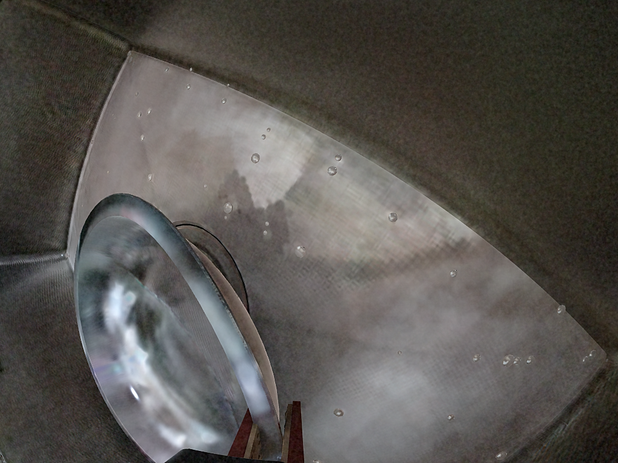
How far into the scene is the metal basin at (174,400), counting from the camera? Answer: 0.186 meters
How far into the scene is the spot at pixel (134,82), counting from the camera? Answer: 0.213 meters
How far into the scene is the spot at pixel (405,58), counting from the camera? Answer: 0.040 meters
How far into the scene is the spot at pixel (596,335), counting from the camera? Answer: 0.079 meters
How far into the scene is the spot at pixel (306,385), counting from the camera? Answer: 0.152 meters
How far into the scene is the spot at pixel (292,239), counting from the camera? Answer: 0.151 meters
